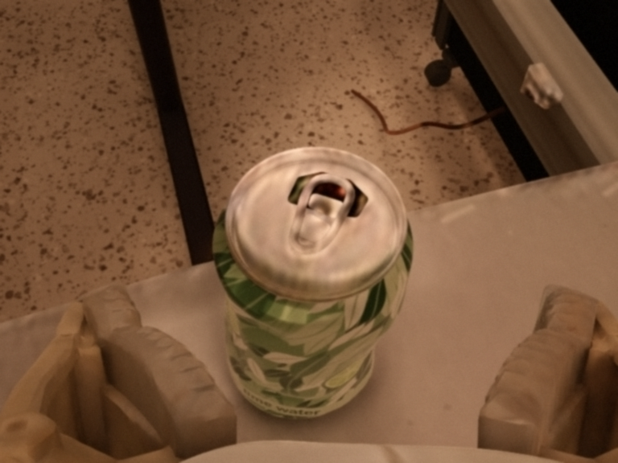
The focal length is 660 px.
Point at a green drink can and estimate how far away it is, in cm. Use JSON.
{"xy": [289, 315], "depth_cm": 18.5}
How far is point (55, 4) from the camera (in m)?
1.720
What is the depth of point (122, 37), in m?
1.656
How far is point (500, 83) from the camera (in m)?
1.024
